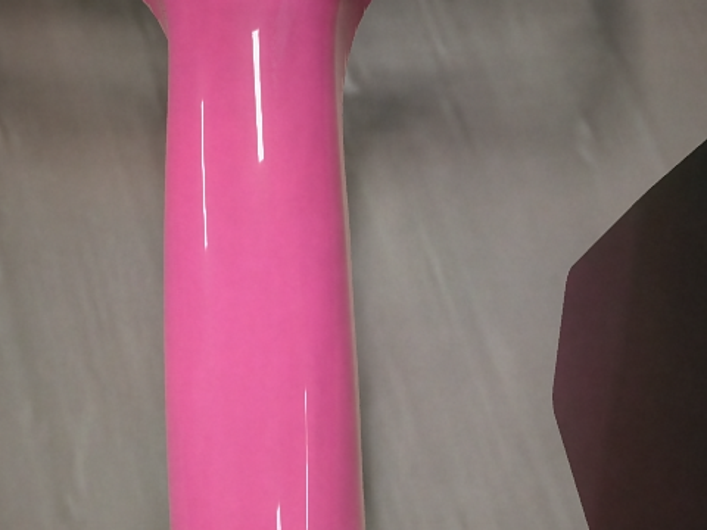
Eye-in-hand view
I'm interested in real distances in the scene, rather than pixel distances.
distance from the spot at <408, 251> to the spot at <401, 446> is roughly 30mm
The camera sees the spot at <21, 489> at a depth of 157mm.
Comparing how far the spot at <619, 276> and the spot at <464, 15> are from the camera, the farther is the spot at <464, 15>.
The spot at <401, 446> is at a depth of 156mm.
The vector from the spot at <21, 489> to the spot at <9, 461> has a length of 5mm.
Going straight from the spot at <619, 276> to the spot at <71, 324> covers 117mm.
